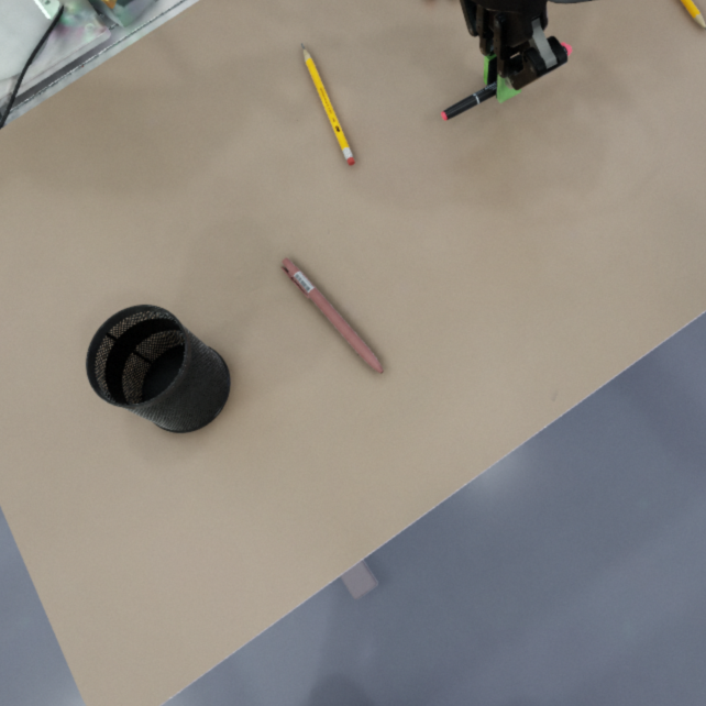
Input: Give the depth of the yellow pencil @ <307, 57> relative to the camera. Answer in a sentence.
Output: I'd say 0.703 meters.
Input: Distance of the black mesh pen holder @ <171, 404> from the lens? Tell me briefly.
Output: Close to 0.537 meters.
Input: Which of the point at <641, 600> and the point at <165, 561> is at the front, depth-wise? Answer in a sentence.
Output: I'd say the point at <165, 561>.
Input: Depth-wise, the point at <587, 584> or the point at <195, 10>: which comes first? Tell me briefly.
Output: the point at <195, 10>
